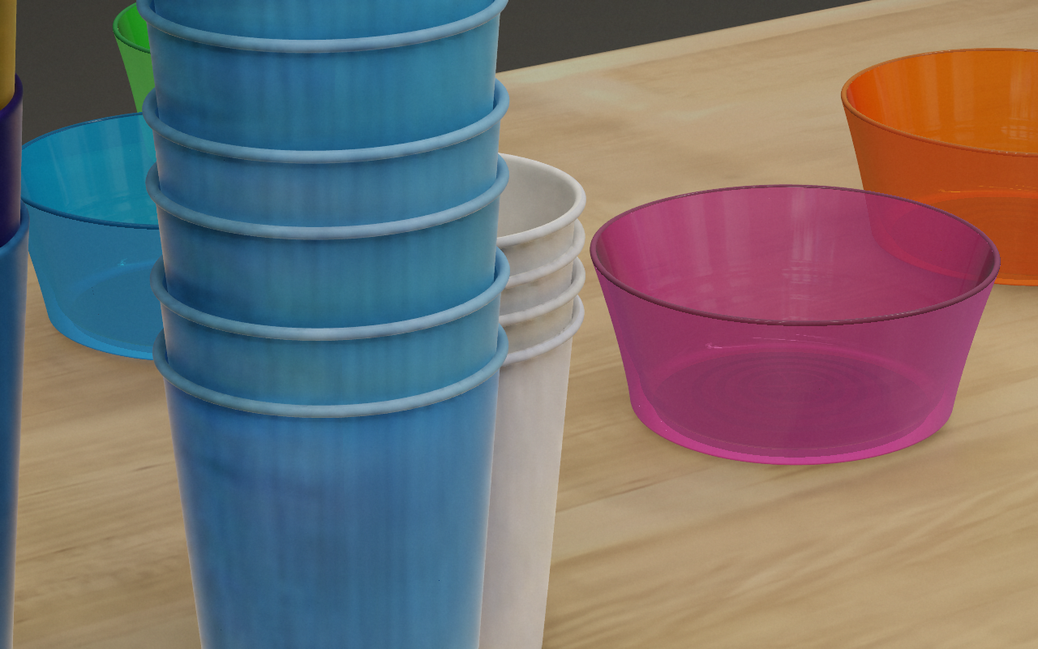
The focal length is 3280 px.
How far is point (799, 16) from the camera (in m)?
1.372
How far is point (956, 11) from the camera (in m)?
1.378
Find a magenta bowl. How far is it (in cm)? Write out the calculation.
Pixel: (855, 346)
Endpoints: (613, 324), (977, 324)
Size in pixels = 977 − 613 = 364 px
True size ≈ 10.3 cm
Depth = focal length × true size ÷ size in pixels = 3280 × 10.3 ÷ 364 = 92.8 cm
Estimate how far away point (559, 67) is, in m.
1.303
